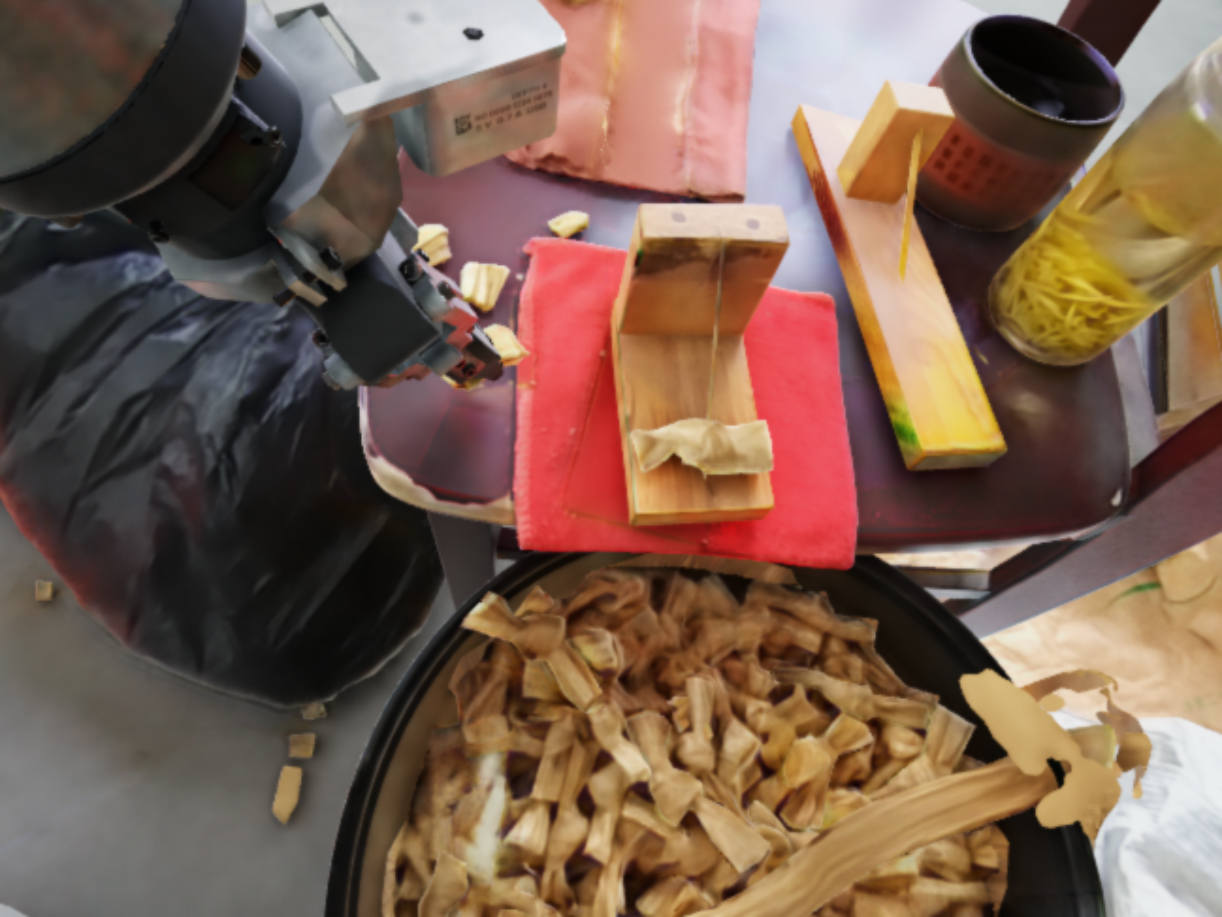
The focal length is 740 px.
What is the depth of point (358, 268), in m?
0.187
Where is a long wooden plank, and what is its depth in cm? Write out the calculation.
Location: (908, 368)
Opposite edges: (869, 109), (987, 464)
Span in the image = sqrt((987 - 869)**2 + (464 - 109)**2) = 374 px
True span ~ 18.9 cm
Depth = focal length * true span / span in the image = 740 * 18.9 / 374 = 37.4 cm
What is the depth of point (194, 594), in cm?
56.2
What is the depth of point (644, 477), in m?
0.307
